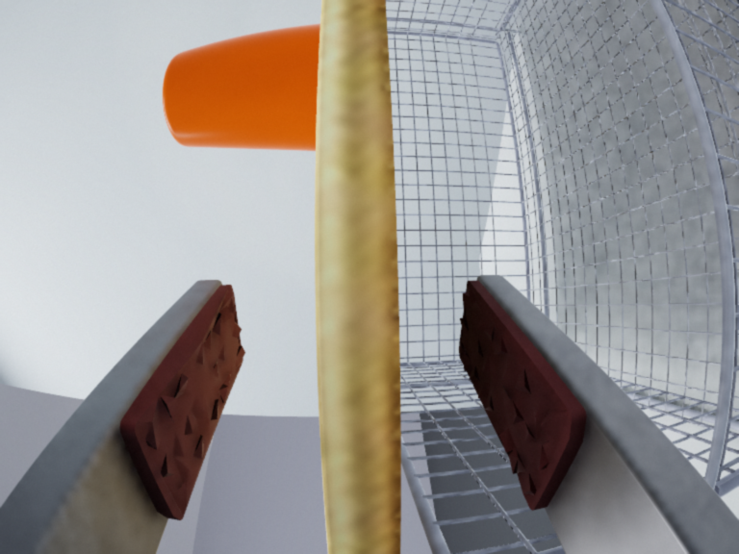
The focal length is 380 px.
I'm trying to tell which is farther from the camera, the surface at (301, 94) or the surface at (372, 68).
=> surface at (301, 94)
Can you tell how far the surface at (263, 39) is from the camera, in centimeters? Just the number.
=> 14.8
Depth to the surface at (530, 489), please. (in centimeters) Just the number.
=> 3.8
Tell me which of the surface at (267, 50) and the surface at (169, 346) is more distant from the lens.
=> surface at (267, 50)
